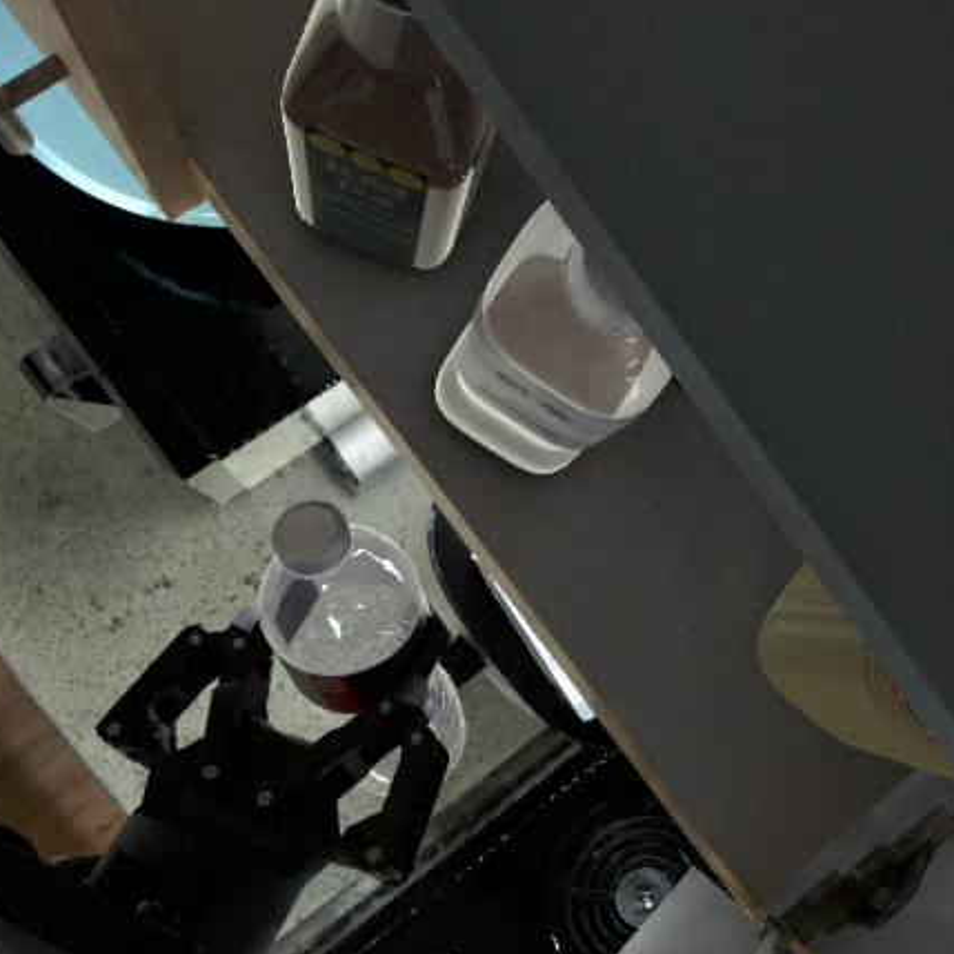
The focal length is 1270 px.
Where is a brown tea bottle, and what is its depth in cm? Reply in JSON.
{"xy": [388, 85], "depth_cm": 36.8}
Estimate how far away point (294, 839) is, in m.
0.490
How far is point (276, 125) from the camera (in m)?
0.509
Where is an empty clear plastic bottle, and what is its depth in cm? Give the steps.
Location: (356, 612)
Endpoints: (280, 659), (417, 574)
Apparent size = √((417 − 280)² + (659 − 574)²) = 161 px
True size ≈ 6.4 cm
Depth = focal length × true size ÷ apparent size = 1270 × 6.4 ÷ 161 = 50.5 cm
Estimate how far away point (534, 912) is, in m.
1.127
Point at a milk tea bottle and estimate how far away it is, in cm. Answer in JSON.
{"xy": [543, 392], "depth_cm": 37.7}
